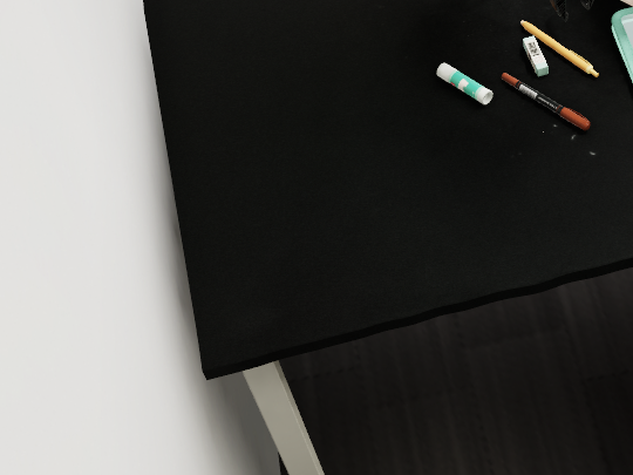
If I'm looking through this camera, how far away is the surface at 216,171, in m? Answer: 1.64
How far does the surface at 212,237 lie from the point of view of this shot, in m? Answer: 1.58
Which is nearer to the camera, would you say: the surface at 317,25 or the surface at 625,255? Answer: surface at 625,255
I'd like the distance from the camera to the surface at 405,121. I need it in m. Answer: 1.63
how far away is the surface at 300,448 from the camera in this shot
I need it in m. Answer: 1.74
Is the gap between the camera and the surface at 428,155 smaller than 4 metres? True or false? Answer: true
